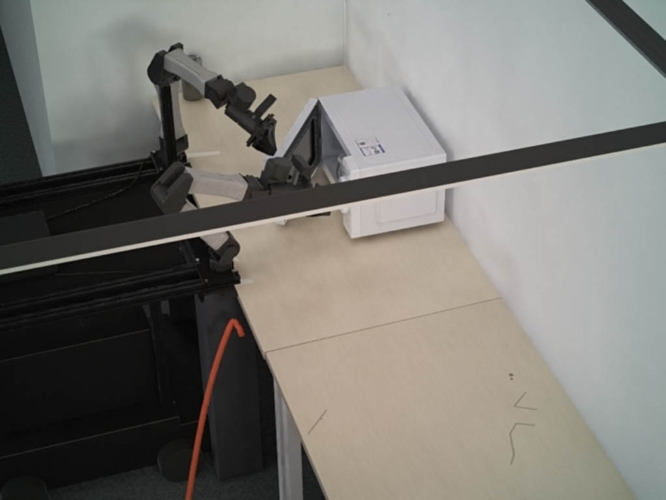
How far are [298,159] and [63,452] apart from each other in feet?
3.795

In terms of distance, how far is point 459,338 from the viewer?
3.878 metres

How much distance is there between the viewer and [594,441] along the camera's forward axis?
3.552 metres

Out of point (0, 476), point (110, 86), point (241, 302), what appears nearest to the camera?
point (241, 302)

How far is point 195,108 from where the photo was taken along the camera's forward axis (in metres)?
4.888

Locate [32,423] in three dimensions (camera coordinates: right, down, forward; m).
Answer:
(-0.912, 0.527, 4.339)

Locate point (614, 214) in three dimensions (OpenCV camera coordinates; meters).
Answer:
(0.634, -0.080, 3.218)

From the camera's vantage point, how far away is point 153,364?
435.9 centimetres

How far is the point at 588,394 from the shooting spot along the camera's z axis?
355.7 centimetres

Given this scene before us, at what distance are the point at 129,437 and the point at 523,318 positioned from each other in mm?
1293

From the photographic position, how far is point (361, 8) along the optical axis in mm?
4803

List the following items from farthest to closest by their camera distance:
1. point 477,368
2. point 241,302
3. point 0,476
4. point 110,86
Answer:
1. point 110,86
2. point 0,476
3. point 241,302
4. point 477,368

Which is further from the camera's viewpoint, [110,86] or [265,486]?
[110,86]

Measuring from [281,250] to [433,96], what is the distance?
0.646m

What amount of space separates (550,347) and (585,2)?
0.995m

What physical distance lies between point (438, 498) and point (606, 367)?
51.1cm

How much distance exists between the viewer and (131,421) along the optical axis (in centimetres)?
436.2

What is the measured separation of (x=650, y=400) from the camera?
3.221 meters

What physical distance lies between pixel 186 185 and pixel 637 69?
1.359m

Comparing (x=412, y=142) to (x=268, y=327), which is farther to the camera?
(x=412, y=142)

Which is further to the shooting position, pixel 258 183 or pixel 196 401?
pixel 196 401

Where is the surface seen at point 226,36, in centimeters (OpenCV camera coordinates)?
(-36.6, -73.3, 491.6)

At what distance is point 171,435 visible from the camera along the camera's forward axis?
14.566ft
